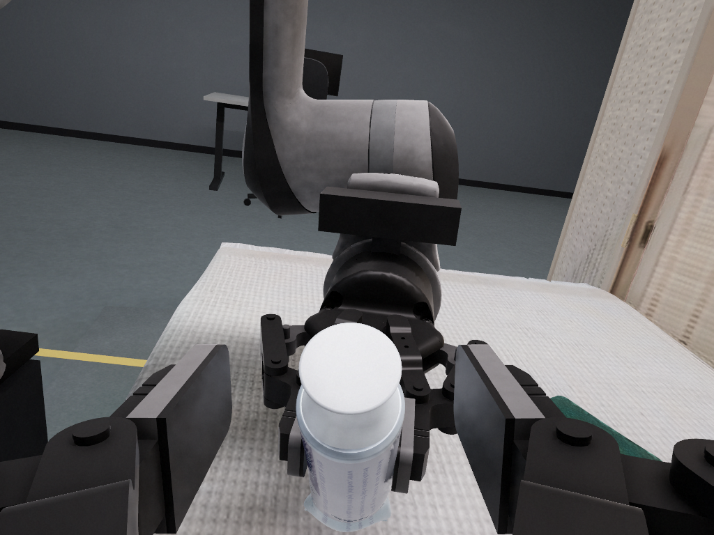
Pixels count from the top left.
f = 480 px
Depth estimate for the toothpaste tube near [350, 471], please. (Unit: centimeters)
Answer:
15.9 centimeters
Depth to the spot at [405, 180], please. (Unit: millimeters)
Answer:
329 millimeters
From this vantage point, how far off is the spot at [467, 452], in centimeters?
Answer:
10.5 centimeters
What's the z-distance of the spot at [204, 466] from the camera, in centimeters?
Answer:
9.9 centimeters
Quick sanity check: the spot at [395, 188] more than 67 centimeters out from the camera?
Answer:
No
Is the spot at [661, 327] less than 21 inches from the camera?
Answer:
No
